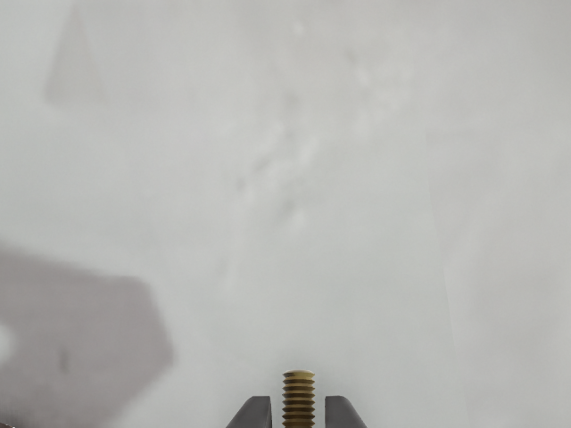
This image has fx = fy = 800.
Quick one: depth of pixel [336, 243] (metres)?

Pixel [336, 243] sits about 0.150m away.

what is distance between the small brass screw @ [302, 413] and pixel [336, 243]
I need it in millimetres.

They're about 43mm apart.

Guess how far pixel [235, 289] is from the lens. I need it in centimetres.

Its depth is about 15.1cm.

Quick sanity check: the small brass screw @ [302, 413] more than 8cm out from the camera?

Yes

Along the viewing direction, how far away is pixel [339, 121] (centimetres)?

I'd say 14.9cm.

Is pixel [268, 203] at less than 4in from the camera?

No

